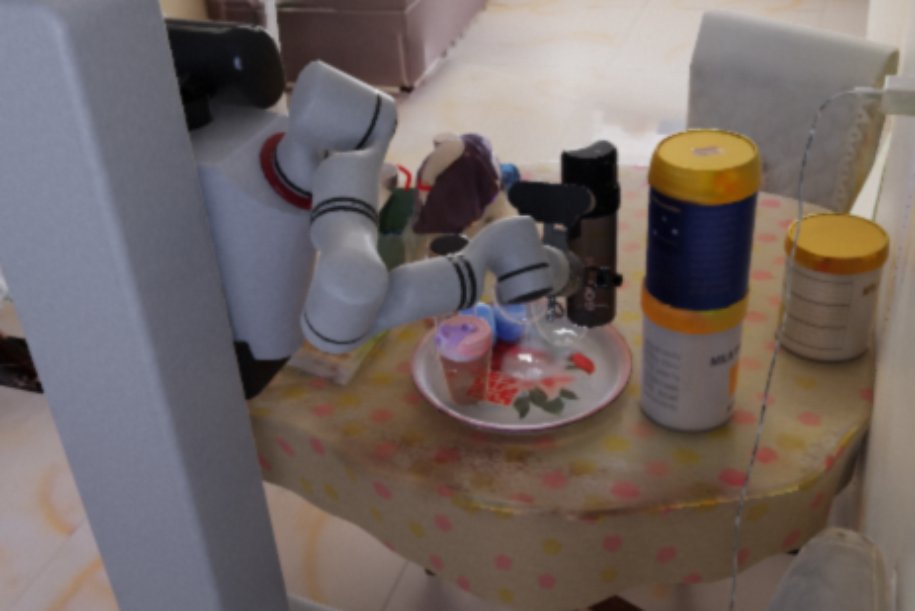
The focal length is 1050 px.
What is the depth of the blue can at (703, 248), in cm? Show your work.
Physical span ≈ 12.1 cm
Opposite edges: (646, 246), (750, 251)
Span in the image = √((750 − 646)² + (251 − 246)²) = 104 px
Distance from the camera = focal length × physical span ÷ span in the image = 1050 × 12.1 ÷ 104 = 122.2 cm
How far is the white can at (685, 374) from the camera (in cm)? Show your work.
Physical span ≈ 12.1 cm
Opposite edges: (640, 371), (736, 378)
Span in the image = √((736 − 640)² + (378 − 371)²) = 96 px
Distance from the camera = focal length × physical span ÷ span in the image = 1050 × 12.1 ÷ 96 = 132.3 cm
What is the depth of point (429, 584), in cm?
223.6
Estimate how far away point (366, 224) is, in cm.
104.4
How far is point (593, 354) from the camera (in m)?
1.568
